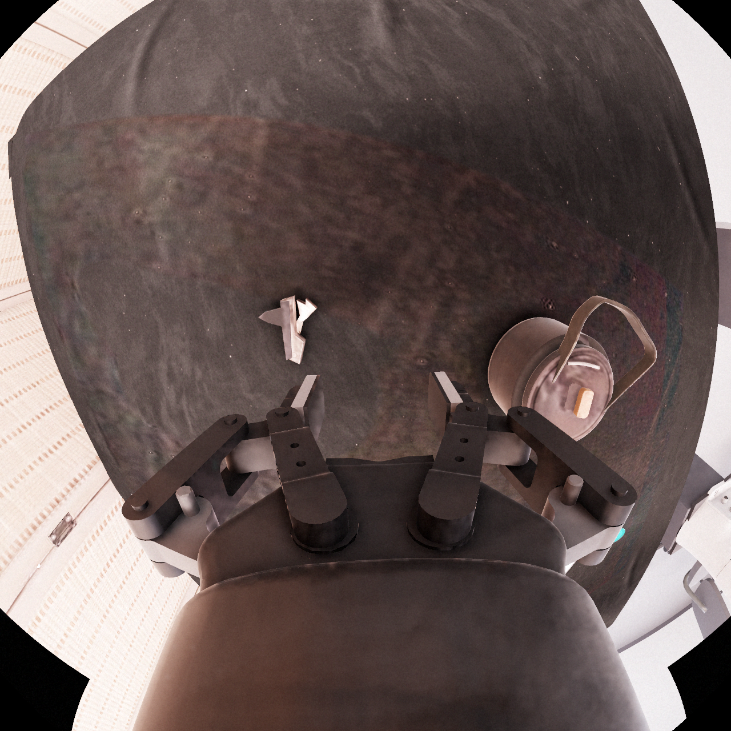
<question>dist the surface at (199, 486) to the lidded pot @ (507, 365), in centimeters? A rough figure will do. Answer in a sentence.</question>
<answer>A straight line from the surface at (199, 486) to the lidded pot @ (507, 365) would be 21 centimeters long.</answer>
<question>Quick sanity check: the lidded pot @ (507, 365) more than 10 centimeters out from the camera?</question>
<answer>yes</answer>
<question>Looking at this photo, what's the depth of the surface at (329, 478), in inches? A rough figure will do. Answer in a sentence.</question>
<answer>From where the picture was taken, the surface at (329, 478) is about 3 inches away.</answer>
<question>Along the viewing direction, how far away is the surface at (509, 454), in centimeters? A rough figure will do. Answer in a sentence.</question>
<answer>The surface at (509, 454) is at a depth of 11 centimeters.</answer>
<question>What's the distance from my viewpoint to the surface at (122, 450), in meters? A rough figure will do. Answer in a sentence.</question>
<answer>In camera coordinates, the surface at (122, 450) has a depth of 0.31 meters.</answer>
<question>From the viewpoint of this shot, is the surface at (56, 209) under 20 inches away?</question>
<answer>yes</answer>
